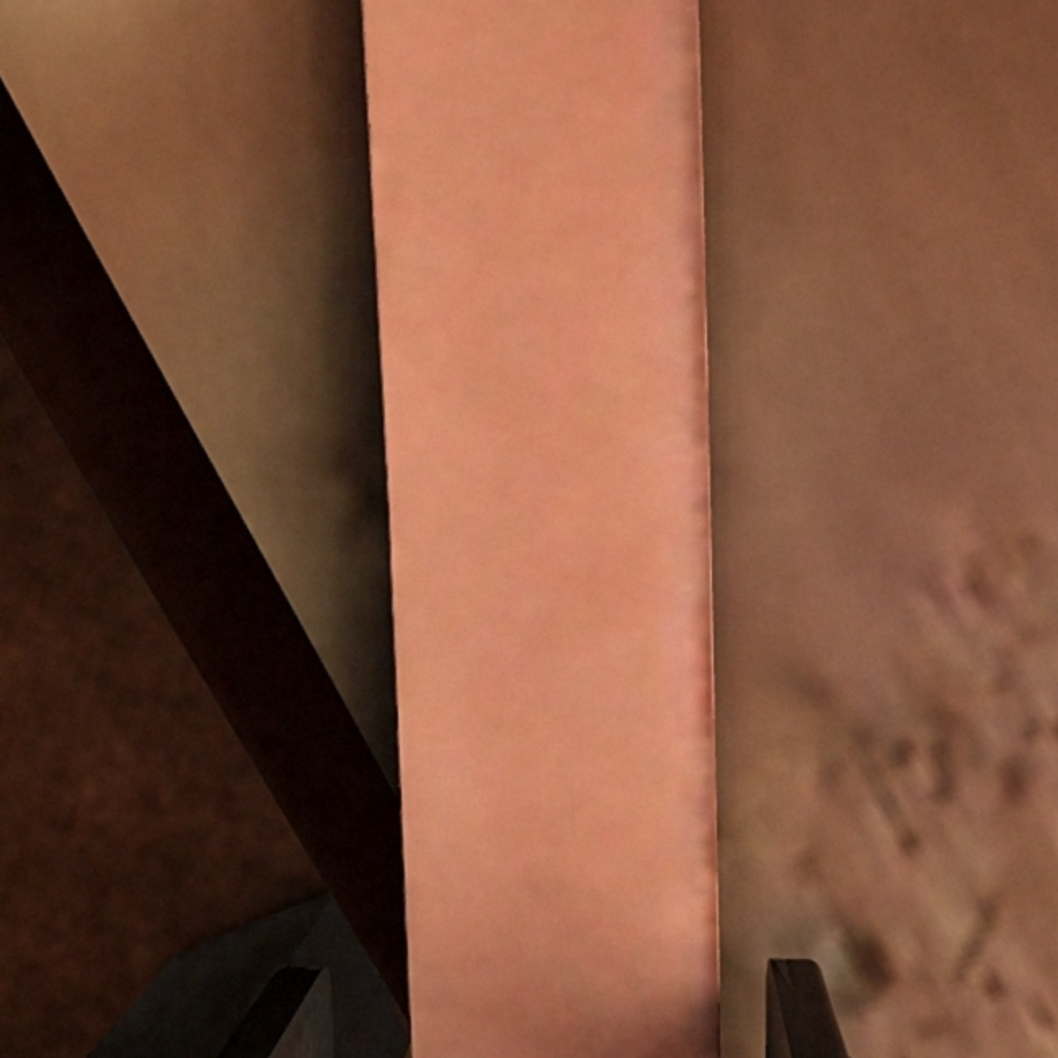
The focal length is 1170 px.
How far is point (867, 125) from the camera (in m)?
0.150
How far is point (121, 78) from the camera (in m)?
0.149
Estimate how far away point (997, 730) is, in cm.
15.9
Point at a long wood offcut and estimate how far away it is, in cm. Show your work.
Location: (512, 83)
Edge pixels: (390, 543), (710, 535)
Apparent size = √((710 − 390)² + (543 − 535)²) = 320 px
True size ≈ 3.8 cm
Depth = focal length × true size ÷ apparent size = 1170 × 3.8 ÷ 320 = 13.9 cm
